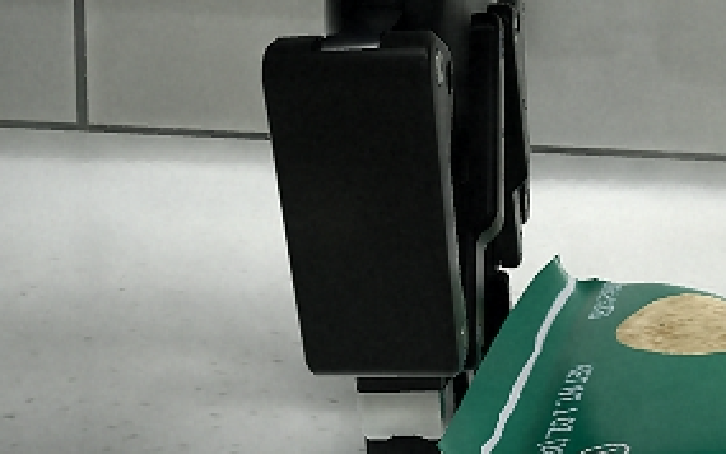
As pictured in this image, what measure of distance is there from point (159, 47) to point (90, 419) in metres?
0.378

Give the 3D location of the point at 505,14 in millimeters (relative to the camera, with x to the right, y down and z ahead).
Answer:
(30, -44, 273)

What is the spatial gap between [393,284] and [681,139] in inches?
19.21

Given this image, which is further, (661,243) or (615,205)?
(615,205)

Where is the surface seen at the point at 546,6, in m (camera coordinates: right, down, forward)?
(0.092, -0.110, 0.658)

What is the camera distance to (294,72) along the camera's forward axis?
0.671ft

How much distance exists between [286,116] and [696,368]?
99 mm

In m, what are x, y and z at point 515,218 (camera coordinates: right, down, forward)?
(0.035, -0.002, 0.302)

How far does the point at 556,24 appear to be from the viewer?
2.166ft

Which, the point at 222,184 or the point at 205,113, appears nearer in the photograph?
the point at 222,184

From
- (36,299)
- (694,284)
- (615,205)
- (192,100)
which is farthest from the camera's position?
(192,100)

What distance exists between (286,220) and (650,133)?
0.488 metres

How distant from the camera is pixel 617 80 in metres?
0.666

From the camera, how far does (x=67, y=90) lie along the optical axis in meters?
0.678

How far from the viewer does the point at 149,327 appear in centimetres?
38.7

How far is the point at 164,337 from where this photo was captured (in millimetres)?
379

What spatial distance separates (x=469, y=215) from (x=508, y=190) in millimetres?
55

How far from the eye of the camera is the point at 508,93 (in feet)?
0.918

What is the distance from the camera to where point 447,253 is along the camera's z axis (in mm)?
212

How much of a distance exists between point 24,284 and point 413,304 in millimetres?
239

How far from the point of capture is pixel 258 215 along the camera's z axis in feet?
1.721

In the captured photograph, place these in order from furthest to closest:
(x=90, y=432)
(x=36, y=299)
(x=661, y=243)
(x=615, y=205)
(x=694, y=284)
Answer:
(x=615, y=205)
(x=661, y=243)
(x=694, y=284)
(x=36, y=299)
(x=90, y=432)
